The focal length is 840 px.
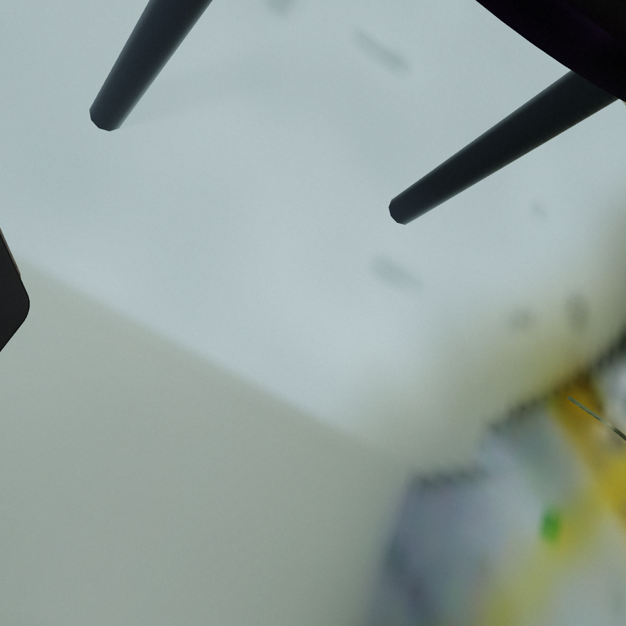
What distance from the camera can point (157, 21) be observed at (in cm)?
81.4

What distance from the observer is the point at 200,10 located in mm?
794

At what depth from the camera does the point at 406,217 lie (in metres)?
1.186

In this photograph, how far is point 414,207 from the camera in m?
1.159

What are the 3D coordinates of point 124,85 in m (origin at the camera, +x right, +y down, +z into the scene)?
(-0.211, -0.255, 0.927)

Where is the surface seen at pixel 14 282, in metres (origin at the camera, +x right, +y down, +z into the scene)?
(-0.037, -0.004, 0.105)

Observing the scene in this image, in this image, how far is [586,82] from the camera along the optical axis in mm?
857

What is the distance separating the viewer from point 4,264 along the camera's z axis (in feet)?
0.333

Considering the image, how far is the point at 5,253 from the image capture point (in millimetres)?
101

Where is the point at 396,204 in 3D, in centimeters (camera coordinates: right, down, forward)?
(12.0, -15.5, 118.8)

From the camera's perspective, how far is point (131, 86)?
92.7 centimetres

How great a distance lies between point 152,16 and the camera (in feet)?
2.669
